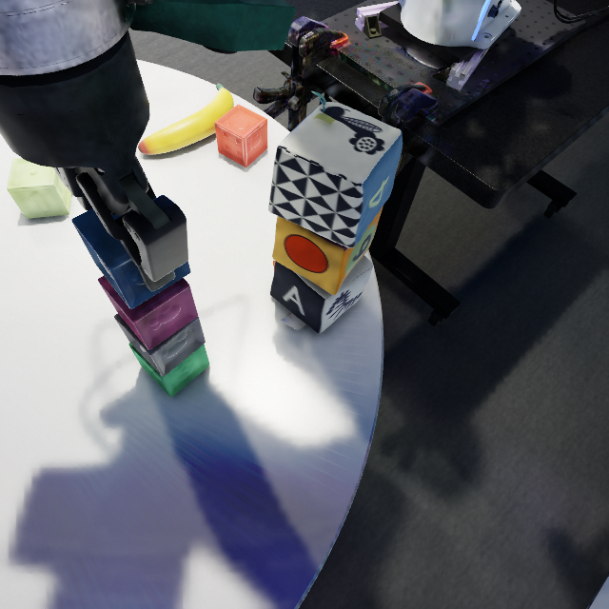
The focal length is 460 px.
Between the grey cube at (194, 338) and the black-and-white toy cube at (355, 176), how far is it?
22.2 centimetres
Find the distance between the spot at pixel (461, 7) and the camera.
70.2 centimetres
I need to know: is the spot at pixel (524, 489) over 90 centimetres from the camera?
yes
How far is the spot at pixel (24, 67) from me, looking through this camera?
17.6 centimetres
